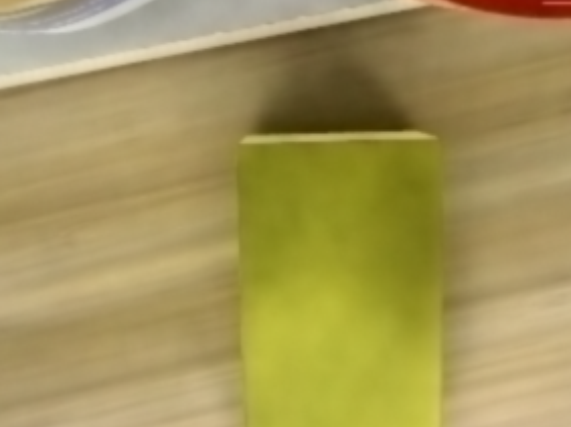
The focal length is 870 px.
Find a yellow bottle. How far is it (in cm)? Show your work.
Position in the image: (377, 343)
Endpoints: (243, 363), (443, 363)
Apparent size = 443 - 243 = 200 px
True size ≈ 4.7 cm
Distance = focal length * true size / apparent size = 870 * 4.7 / 200 = 20.4 cm
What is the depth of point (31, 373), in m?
0.252
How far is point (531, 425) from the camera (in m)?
0.255
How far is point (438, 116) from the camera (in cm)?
24.1
